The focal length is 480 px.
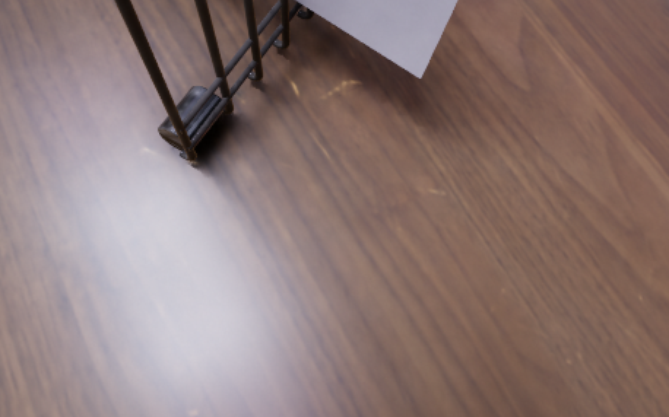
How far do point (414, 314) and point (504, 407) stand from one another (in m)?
0.045

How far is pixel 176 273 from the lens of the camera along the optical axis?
0.585 feet

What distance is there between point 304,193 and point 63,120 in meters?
0.102

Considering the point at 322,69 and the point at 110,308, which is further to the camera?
the point at 322,69

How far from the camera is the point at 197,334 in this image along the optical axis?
171 mm

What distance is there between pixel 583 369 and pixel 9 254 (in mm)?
214

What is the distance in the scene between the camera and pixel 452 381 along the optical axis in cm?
17.0

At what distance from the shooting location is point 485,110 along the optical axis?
0.209 meters

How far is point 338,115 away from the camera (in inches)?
8.05

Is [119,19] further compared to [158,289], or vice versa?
[119,19]

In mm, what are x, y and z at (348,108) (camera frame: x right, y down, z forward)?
(6, -42, 206)

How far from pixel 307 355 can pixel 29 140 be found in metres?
0.139

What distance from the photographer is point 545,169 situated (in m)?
0.201

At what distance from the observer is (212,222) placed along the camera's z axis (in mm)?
186

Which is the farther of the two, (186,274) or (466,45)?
(466,45)

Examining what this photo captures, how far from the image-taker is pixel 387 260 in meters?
0.184

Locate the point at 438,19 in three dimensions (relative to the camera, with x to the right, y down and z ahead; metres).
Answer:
(0.033, -0.059, 0.155)
